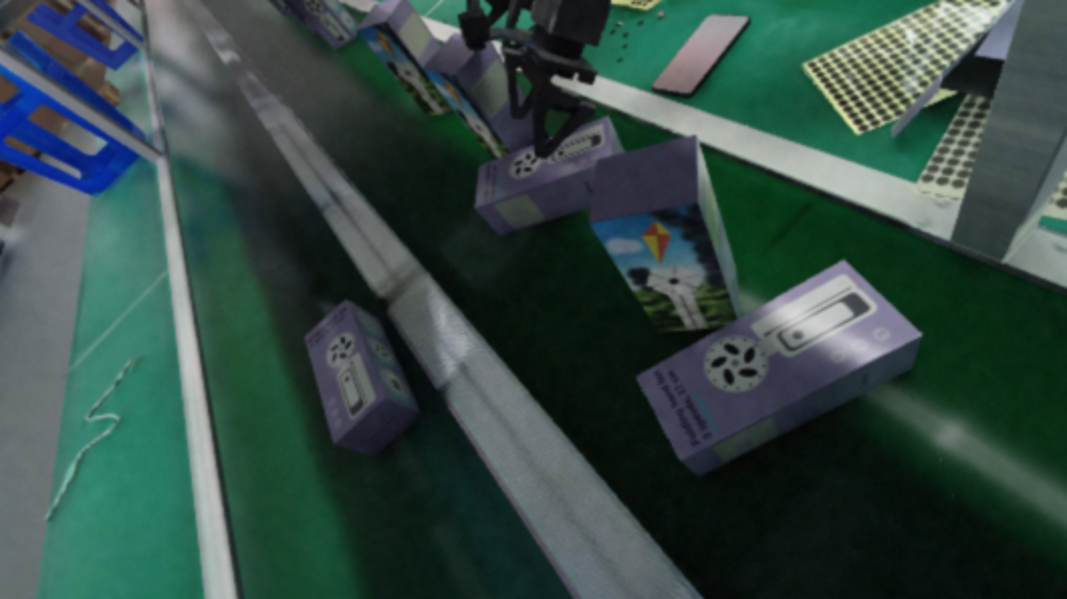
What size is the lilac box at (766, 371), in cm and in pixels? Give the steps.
Physical span ≈ 19.2 cm
Endpoints: (661, 427), (892, 306)
Span in the image = √((892 - 661)² + (427 - 306)²) = 261 px
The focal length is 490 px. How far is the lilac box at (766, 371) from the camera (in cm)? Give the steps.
Depth = focal length · physical span / span in the image = 490 · 19.2 / 261 = 36.0 cm
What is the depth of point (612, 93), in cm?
72.1
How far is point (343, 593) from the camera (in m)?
0.526
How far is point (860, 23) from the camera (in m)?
0.576
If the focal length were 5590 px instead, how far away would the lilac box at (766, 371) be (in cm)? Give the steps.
Depth = focal length · physical span / span in the image = 5590 · 19.2 / 261 = 411.2 cm
